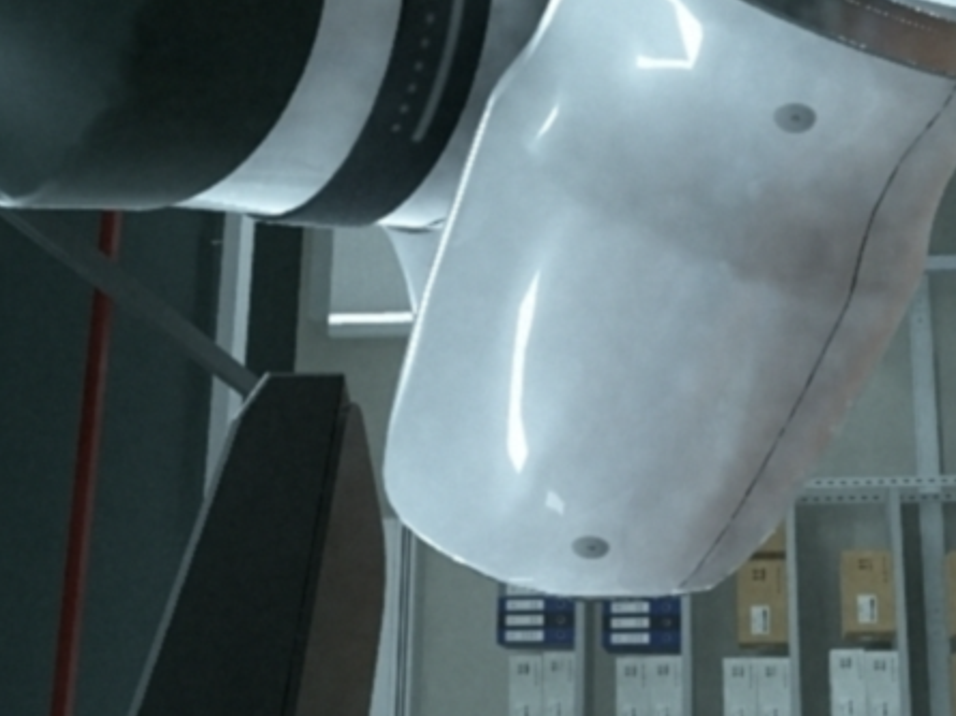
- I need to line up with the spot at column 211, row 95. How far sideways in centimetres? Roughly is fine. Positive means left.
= +8
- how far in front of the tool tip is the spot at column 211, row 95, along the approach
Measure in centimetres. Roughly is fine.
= 15
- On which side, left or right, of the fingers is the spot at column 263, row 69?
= left
